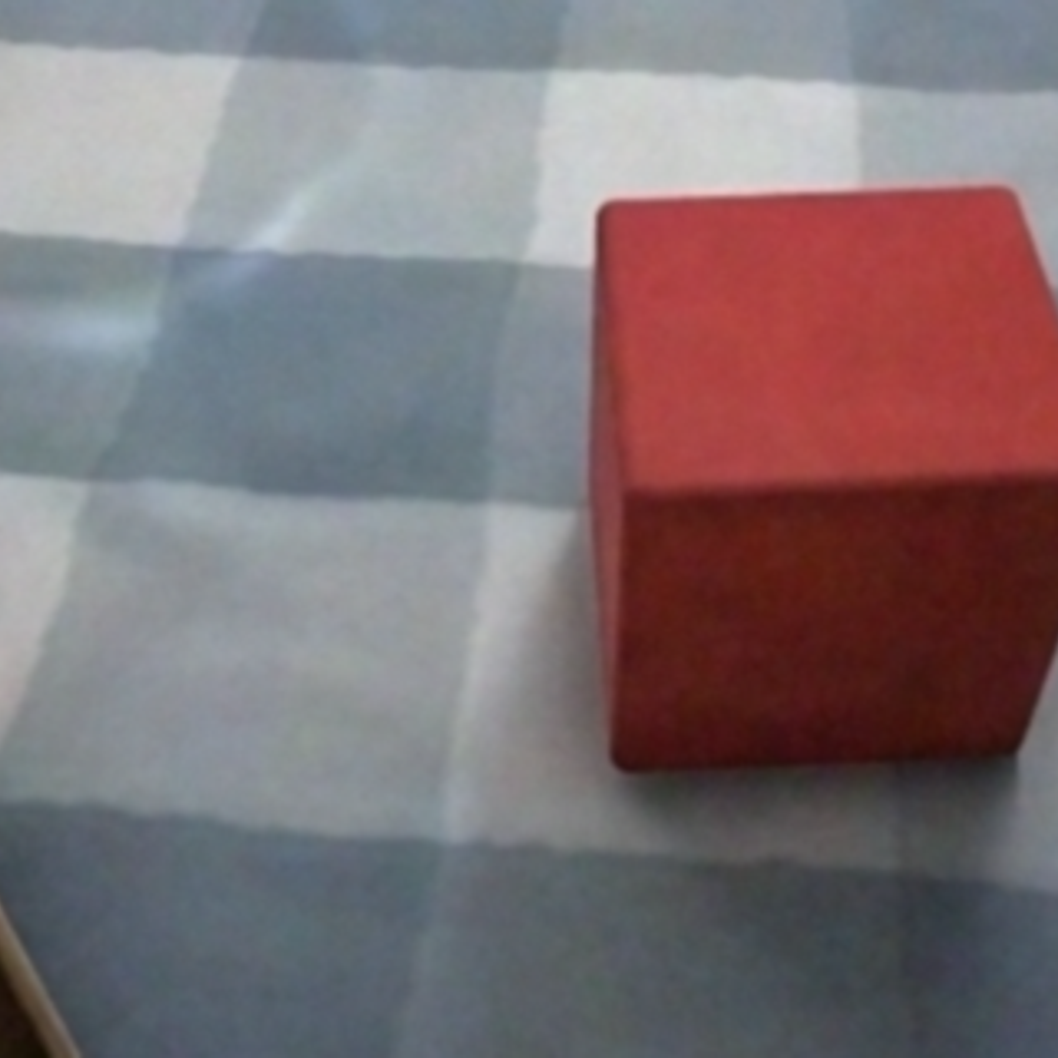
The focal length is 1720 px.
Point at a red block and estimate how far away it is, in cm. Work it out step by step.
Position in the image: (762, 606)
Opposite edges: (840, 191), (864, 763)
Span in the image = sqrt((864 - 840)**2 + (763 - 191)**2) = 573 px
Physical span ~ 6.7 cm
Depth = focal length * physical span / span in the image = 1720 * 6.7 / 573 = 20.1 cm
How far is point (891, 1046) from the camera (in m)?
0.185
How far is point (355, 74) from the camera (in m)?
0.306
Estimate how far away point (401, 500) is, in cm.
23.7
